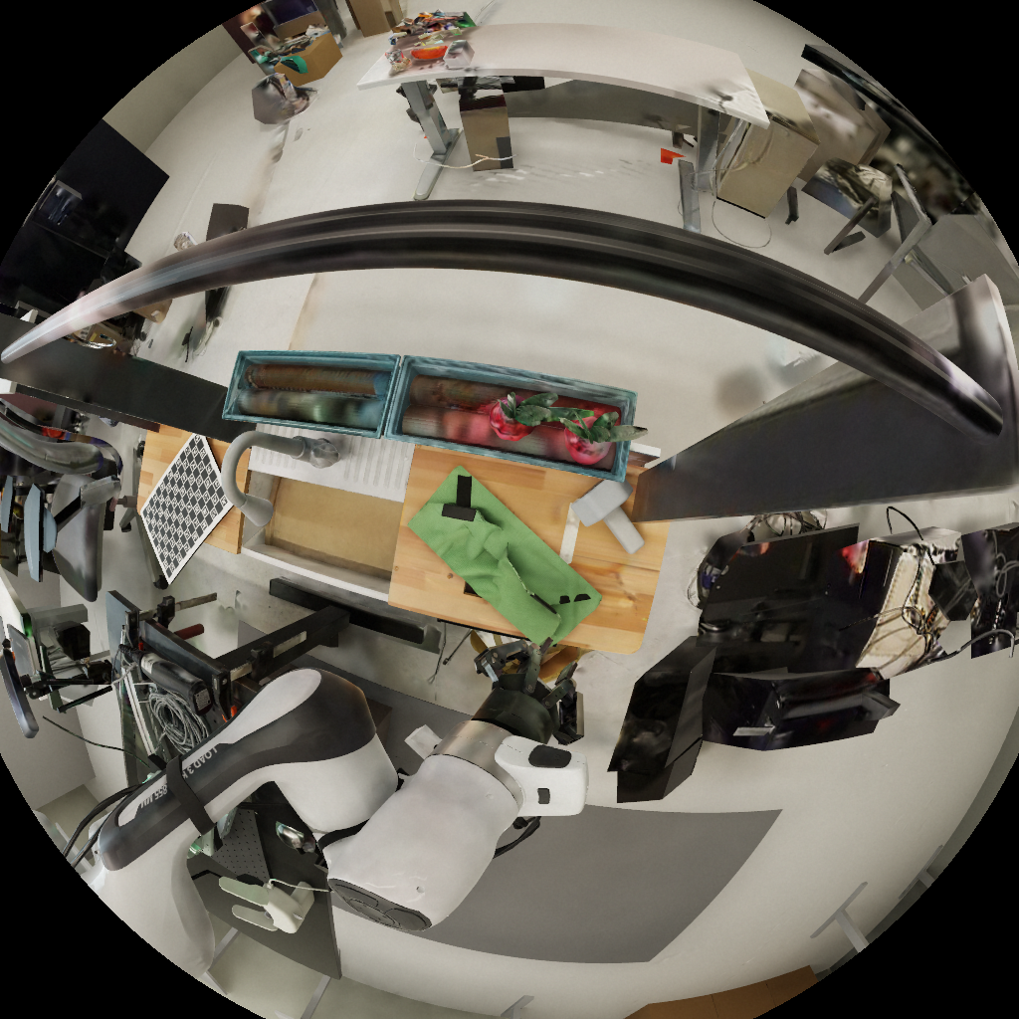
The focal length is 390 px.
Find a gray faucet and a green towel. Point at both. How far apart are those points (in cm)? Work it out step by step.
Gray faucet: pixel (258, 509), depth ≈ 43.4 cm
Green towel: pixel (553, 593), depth ≈ 55.0 cm
Offset across the image ≈ 40.9 cm
Depth offset = 55.0 - 43.4 = 11.6 cm
Distance = sqrt(offset across the image^2 + depth offset^2) = sqrt(40.9^2 + 11.6^2) = 42.5 cm
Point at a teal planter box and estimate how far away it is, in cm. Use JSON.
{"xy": [442, 394], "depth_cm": 41.5}
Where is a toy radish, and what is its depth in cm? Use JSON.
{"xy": [603, 432], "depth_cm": 34.1}
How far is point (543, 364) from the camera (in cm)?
114.0
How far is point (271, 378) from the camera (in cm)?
43.4
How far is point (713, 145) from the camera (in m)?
0.819
